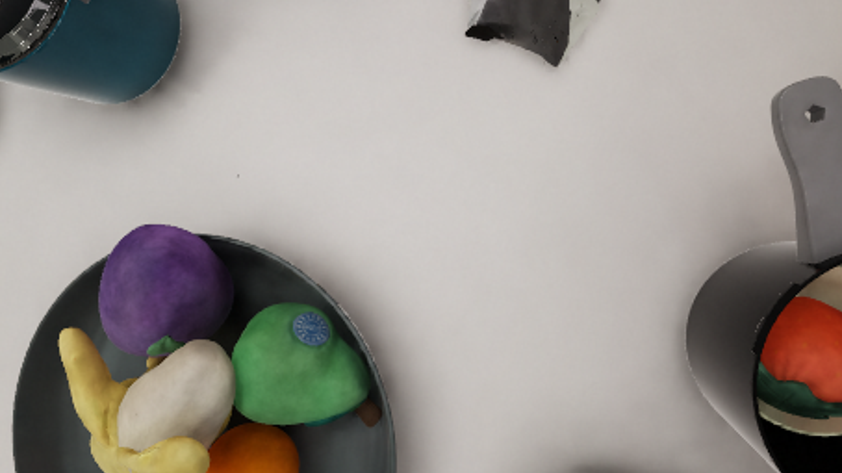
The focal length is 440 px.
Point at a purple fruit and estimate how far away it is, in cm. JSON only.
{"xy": [178, 269], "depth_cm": 22.0}
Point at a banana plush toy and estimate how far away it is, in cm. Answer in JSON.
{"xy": [167, 401], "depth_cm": 21.0}
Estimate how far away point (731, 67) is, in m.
0.250
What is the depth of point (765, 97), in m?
0.247
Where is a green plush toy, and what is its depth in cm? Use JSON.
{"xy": [275, 345], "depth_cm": 23.3}
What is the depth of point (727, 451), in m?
0.247
